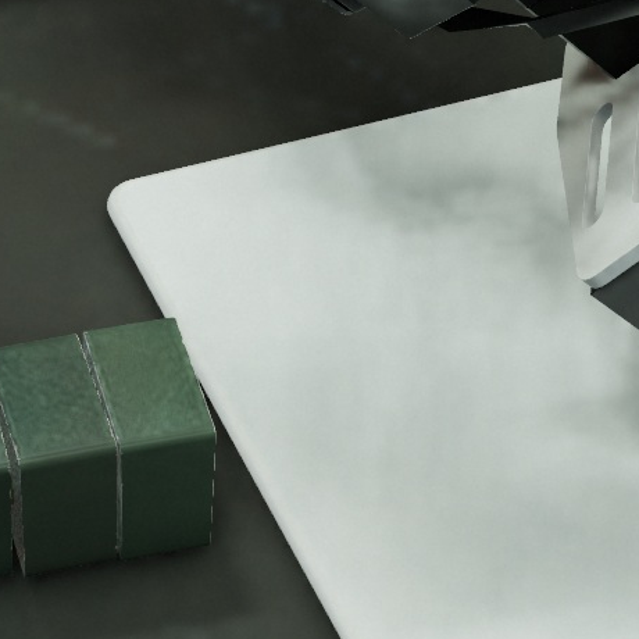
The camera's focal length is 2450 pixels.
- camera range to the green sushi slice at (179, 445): 52 cm
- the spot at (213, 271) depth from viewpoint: 60 cm
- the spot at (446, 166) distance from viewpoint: 63 cm
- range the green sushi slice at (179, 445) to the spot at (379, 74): 18 cm
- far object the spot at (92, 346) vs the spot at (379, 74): the spot at (379, 74)
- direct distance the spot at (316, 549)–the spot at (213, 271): 9 cm
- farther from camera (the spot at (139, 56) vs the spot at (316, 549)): the spot at (139, 56)
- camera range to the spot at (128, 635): 53 cm
